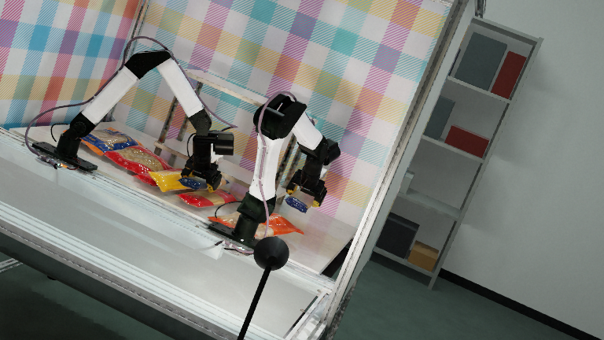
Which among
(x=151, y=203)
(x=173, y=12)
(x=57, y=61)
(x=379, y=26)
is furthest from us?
(x=173, y=12)

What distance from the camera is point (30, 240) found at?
5.331ft

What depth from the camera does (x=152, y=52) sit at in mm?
2103

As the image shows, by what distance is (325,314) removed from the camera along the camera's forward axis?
5.812ft

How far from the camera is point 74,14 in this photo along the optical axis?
2.507m

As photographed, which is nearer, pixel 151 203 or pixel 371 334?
pixel 151 203

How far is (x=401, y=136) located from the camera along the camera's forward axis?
1682 millimetres

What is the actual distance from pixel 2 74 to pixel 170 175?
0.616 meters

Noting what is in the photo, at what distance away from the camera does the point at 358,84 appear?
9.040 ft

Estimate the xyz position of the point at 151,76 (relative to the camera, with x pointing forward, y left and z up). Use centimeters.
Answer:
(295.2, 62.0, 38.4)

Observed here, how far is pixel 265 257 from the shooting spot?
4.581 ft

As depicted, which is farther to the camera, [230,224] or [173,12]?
[173,12]

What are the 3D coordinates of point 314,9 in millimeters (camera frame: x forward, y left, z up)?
(2767, -47, 617)

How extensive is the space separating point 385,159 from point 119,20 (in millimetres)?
1172

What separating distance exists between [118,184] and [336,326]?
43.95 inches

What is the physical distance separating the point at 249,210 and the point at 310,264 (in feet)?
0.838

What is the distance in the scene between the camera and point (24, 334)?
8.627 feet
